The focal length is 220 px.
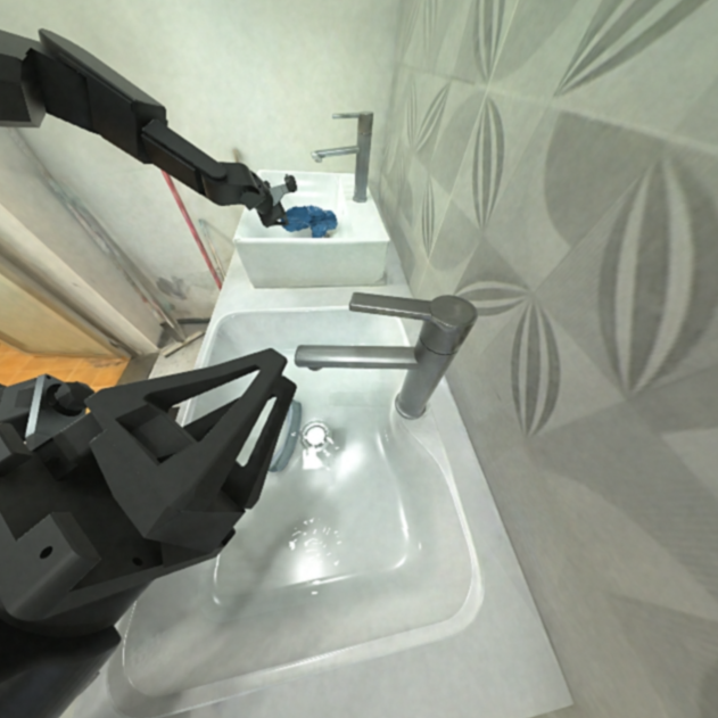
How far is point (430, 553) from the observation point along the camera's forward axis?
309mm

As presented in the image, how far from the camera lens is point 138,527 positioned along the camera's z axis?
71 millimetres

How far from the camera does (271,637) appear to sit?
0.239 metres

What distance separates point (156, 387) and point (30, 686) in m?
0.091

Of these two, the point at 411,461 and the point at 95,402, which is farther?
the point at 411,461

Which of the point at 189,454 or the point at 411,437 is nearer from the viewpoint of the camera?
the point at 189,454

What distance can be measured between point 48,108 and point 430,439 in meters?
0.897

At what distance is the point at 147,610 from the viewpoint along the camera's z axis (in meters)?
0.225

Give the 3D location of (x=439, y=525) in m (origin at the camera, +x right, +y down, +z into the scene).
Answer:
(0.115, 0.230, 0.306)

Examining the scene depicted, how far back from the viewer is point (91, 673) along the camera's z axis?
3.06 inches

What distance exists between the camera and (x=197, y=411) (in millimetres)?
336

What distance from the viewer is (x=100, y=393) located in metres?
0.095

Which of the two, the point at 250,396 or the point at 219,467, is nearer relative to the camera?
the point at 219,467

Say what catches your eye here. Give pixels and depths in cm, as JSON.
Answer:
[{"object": "sink tap", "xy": [362, 146], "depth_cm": 64.1}, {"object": "toilet door", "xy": [30, 328], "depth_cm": 118.0}, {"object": "white sink basin", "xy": [236, 661], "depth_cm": 21.3}, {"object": "floor squeegee", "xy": [59, 189], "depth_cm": 90.1}, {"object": "red broom", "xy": [165, 175], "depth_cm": 86.9}, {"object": "grey tap", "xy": [445, 337], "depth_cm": 19.0}]

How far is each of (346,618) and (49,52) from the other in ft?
3.228

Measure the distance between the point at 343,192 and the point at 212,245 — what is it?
0.792m

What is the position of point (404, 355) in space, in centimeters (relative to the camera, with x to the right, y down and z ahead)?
(5.2, -0.4, 24.3)

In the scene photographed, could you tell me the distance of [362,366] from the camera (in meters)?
0.246
